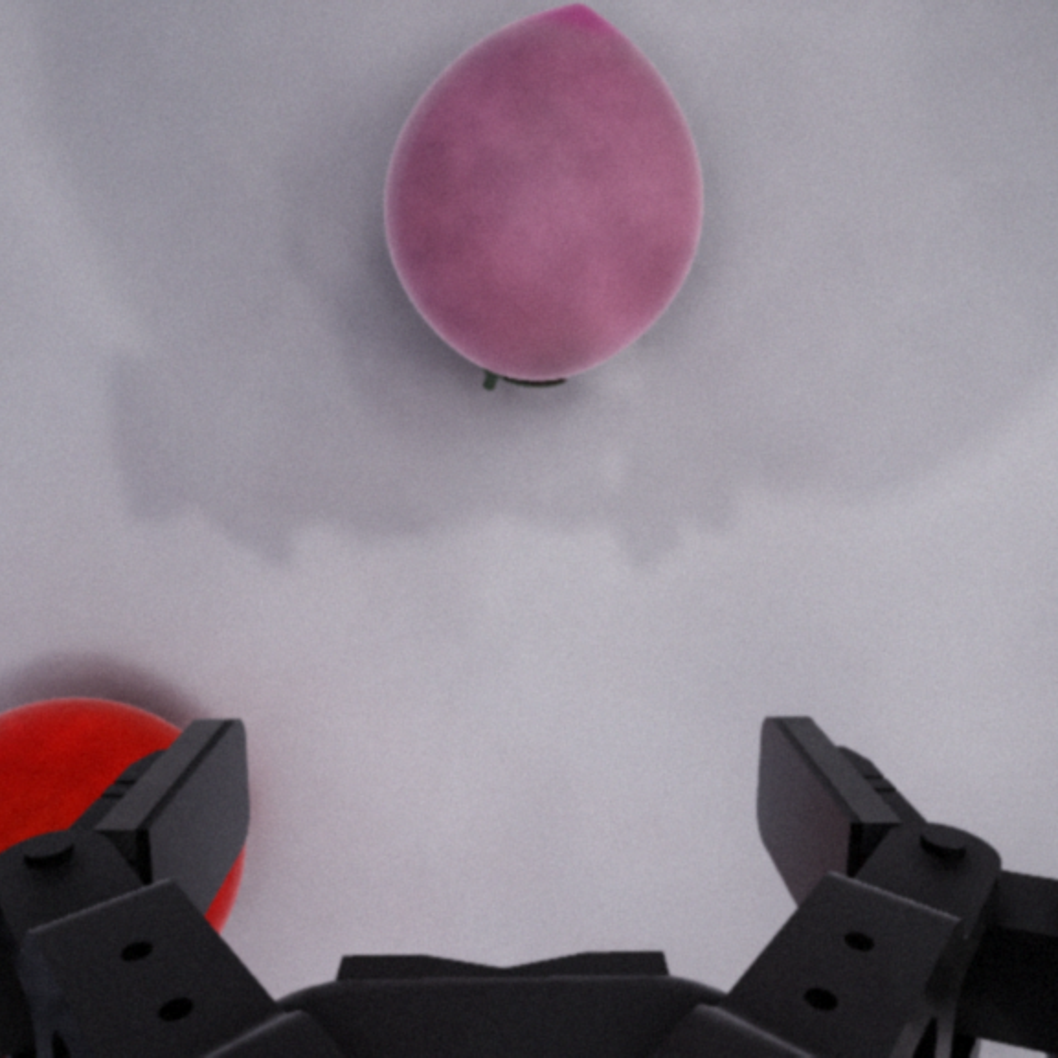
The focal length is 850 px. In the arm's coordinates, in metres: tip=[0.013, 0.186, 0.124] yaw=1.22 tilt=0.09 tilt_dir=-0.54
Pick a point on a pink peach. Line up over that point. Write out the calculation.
Pink peach: at (540, 142)
Where the gripper would land: (513, 597)
Gap right in the picture ≈ 0.004 m
Gap up in the picture ≈ 0.102 m
Picture right, in the arm's axes = (cos(yaw), sin(yaw)) = (cos(1.22), sin(1.22)) = (0.344, 0.939)
Picture up, in the arm's axes = (-sin(yaw), cos(yaw)) = (-0.939, 0.344)
Move = gap right * picture right + gap up * picture up = 0.004 * (0.344, 0.939) + 0.102 * (-0.939, 0.344) = (-0.094, 0.039) m
New position = tip + move = (0.013, 0.186) + (-0.094, 0.039) = (-0.081, 0.225) m
Distance to move = sqrt((-0.094)^2 + 0.039^2) = 0.102 m
Lined up already (within 0.02 m)? 0.102 >= 0.02, so no
